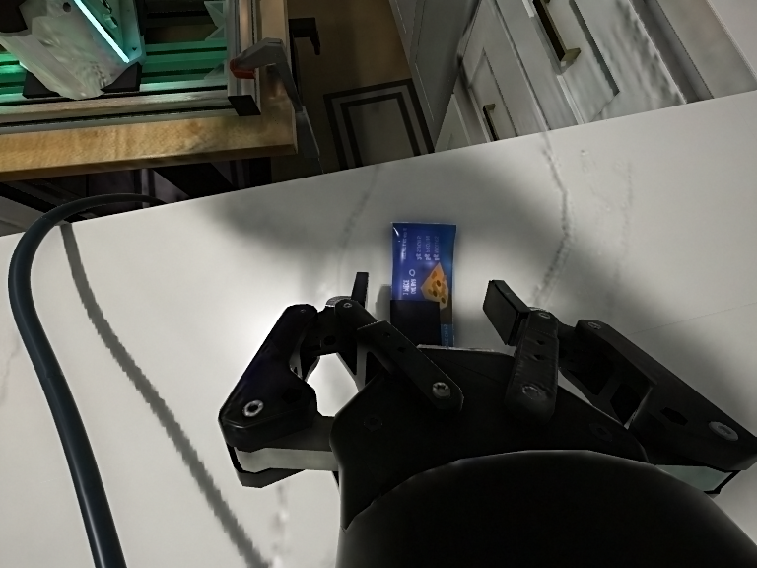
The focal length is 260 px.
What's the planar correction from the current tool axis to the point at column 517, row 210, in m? right by 0.083 meters; up by 0.032 meters
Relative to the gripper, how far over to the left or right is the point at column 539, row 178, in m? right by 0.104 meters
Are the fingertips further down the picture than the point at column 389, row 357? no
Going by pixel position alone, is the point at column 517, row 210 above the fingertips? yes
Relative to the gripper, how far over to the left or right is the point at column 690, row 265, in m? right by 0.216 meters
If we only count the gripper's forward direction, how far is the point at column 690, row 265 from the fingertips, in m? 0.045 meters
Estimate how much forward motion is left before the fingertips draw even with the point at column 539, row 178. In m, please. 0.089 meters
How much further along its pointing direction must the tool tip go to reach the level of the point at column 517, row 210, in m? 0.070 meters
